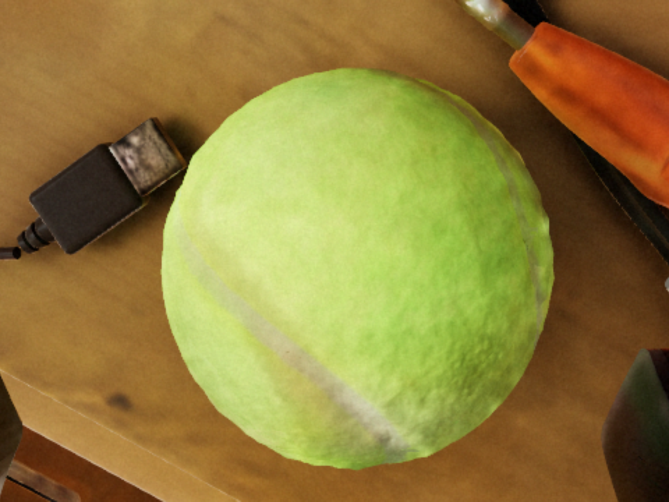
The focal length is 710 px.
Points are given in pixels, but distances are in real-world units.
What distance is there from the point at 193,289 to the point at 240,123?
0.02 metres

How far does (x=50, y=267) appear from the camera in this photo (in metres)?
0.15

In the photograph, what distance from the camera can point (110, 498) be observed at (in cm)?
35.4

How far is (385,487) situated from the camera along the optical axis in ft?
0.53

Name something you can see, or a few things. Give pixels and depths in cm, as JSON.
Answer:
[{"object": "yellow tennis ball", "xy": [294, 237], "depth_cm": 8.7}, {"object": "orange handled spatula", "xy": [581, 94], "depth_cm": 12.6}]

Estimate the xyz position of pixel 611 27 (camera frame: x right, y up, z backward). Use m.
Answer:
(0.054, 0.044, -0.140)

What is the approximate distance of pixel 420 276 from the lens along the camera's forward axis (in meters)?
0.09

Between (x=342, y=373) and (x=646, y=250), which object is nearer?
(x=342, y=373)

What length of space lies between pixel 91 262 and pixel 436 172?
0.09 meters

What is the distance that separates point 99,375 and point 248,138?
3.33 inches

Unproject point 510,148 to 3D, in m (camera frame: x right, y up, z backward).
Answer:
(0.026, 0.015, -0.105)

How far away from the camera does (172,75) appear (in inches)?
5.61

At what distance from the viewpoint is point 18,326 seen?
0.15 m

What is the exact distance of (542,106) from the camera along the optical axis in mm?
143

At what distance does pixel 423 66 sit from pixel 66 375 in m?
0.10

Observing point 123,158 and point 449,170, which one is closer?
point 449,170

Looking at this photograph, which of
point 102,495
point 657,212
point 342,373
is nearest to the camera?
point 342,373

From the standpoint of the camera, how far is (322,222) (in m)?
0.09
